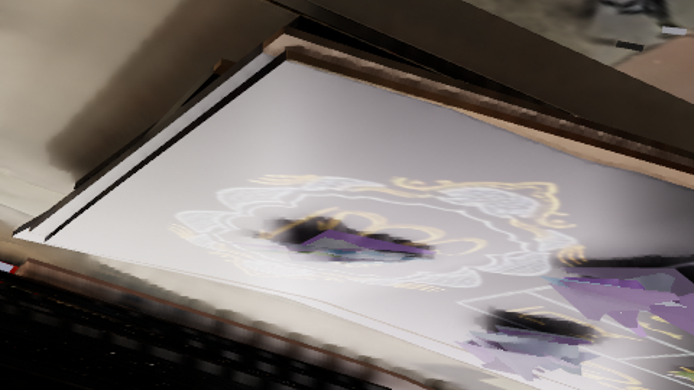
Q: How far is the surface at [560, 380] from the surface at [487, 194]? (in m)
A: 0.274 m
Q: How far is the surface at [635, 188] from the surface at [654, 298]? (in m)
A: 0.069 m
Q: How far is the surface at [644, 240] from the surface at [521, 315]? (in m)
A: 0.124 m
